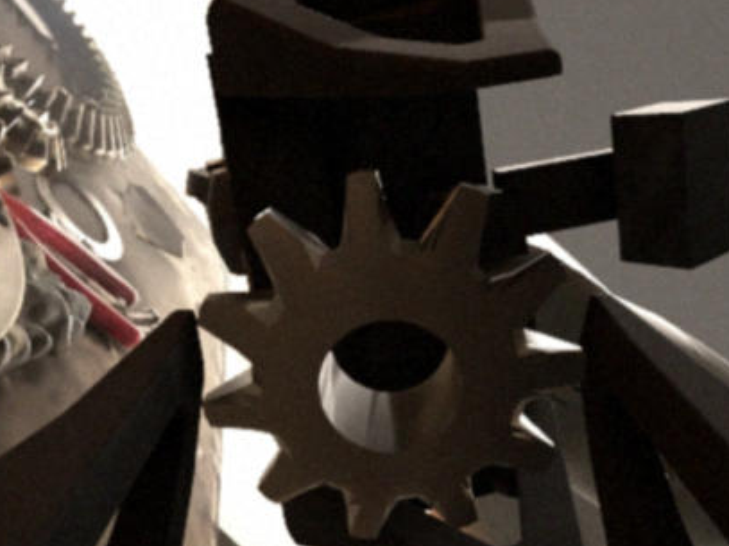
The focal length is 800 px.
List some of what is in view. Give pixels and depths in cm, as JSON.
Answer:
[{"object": "pinion gear", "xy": [385, 276], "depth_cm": 11.3}, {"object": "flat grey polygon", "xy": [172, 238], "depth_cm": 72.6}]

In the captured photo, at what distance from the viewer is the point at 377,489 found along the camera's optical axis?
122mm

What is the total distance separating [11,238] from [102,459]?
10.66 inches

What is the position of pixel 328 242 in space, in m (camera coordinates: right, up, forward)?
(-0.008, 0.007, 0.180)

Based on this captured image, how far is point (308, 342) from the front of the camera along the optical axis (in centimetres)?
11.5

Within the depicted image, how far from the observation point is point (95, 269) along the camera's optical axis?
527 mm

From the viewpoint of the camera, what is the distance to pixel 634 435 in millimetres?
113

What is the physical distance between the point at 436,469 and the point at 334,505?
4.7 cm

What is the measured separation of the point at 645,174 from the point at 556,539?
0.385ft

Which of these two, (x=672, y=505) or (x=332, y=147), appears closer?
(x=672, y=505)

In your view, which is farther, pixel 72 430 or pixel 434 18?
pixel 434 18

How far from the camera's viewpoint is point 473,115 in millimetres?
203

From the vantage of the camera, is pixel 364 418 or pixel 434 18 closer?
pixel 364 418

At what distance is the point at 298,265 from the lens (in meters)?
0.115

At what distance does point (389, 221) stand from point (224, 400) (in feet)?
0.124

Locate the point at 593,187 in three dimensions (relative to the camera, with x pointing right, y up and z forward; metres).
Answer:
(0.066, 0.025, 0.230)

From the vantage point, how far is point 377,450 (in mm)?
119

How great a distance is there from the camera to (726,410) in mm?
85
